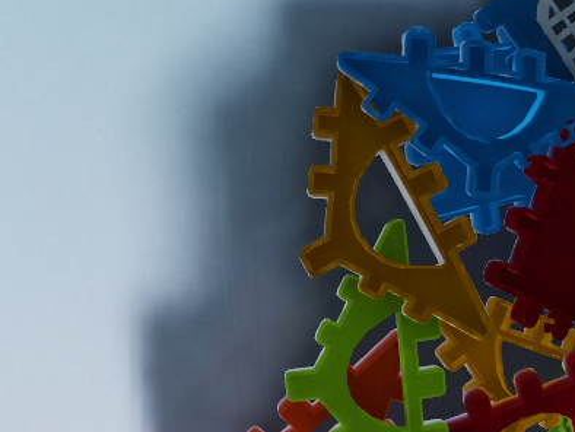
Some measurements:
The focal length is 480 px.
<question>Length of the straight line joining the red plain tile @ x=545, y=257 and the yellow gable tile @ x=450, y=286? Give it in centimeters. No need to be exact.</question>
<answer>3</answer>
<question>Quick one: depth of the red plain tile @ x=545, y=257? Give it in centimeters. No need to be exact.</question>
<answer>11</answer>
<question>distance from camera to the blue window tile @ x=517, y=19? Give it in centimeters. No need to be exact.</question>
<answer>10</answer>
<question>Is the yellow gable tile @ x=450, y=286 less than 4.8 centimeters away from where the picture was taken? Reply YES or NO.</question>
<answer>NO</answer>
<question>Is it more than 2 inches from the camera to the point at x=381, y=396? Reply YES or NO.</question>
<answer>YES</answer>
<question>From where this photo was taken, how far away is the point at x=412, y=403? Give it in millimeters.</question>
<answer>101</answer>
